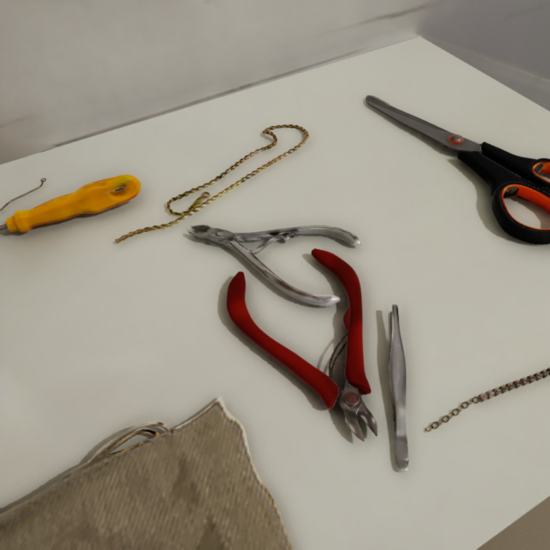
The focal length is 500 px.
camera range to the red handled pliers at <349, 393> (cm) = 24.2
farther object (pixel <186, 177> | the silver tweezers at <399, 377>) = pixel <186, 177>
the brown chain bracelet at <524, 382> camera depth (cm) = 25.0
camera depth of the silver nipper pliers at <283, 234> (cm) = 31.7
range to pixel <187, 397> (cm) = 25.1
